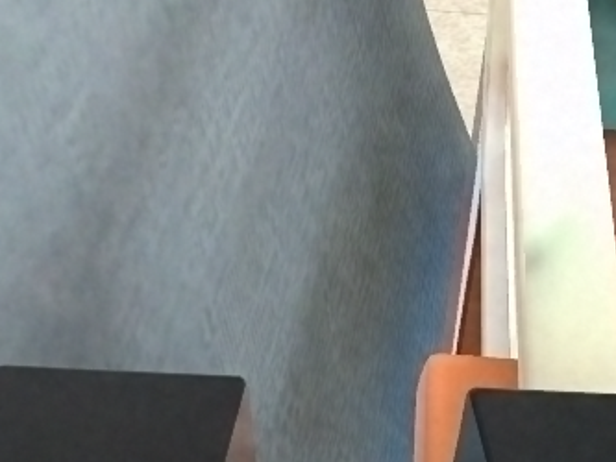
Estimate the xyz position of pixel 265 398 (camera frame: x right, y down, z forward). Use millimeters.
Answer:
(-12, 44, 219)

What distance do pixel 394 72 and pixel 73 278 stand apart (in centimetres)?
22.1

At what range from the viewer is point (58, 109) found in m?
0.119

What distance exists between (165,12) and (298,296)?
0.371ft

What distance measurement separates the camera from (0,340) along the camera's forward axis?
0.114 metres

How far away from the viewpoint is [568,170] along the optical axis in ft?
0.349

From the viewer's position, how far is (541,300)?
0.328 ft

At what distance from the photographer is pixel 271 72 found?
0.200 meters

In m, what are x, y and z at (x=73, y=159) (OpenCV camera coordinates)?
(-0.038, -0.012, 0.124)

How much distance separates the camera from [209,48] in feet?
0.541

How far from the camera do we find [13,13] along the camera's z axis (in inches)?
4.19

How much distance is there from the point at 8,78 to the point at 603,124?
8.79 inches

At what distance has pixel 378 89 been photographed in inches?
11.88

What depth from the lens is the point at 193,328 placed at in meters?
0.173

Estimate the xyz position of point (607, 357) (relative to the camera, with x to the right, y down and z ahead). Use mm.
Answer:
(35, 14, 94)
